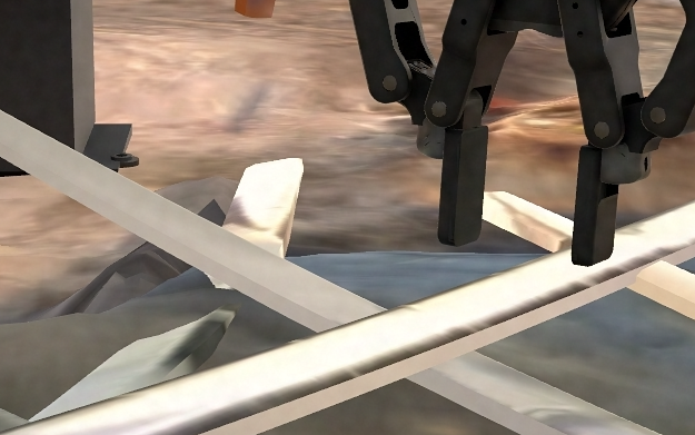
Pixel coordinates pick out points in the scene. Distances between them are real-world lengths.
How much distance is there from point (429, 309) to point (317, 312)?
0.126 ft

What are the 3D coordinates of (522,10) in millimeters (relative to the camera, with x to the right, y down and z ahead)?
(55, -65, 699)

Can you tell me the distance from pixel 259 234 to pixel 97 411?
1.213 feet

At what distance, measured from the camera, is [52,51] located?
47.42 inches

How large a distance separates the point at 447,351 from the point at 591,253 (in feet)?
0.31

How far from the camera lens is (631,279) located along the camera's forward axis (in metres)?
0.76

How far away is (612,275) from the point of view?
74.3cm

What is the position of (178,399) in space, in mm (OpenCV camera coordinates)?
(-40, 43, 523)

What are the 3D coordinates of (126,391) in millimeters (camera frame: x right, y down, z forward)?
(-61, 48, 610)

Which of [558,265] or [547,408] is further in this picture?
[558,265]

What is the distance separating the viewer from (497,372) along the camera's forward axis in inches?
24.46

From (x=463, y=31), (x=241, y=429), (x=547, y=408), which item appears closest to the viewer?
(x=241, y=429)

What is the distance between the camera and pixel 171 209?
80.0 cm

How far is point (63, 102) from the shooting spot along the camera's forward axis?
3.975ft

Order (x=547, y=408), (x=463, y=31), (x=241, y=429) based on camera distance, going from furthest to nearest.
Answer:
(x=463, y=31) > (x=547, y=408) > (x=241, y=429)

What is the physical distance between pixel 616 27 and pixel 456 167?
6.8 cm

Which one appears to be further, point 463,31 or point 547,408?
point 463,31

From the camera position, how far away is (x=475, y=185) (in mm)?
729

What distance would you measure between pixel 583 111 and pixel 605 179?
23mm

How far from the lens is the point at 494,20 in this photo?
27.77 inches

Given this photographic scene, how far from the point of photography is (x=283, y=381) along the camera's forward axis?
0.55 meters

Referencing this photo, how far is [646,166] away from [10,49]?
1.900ft
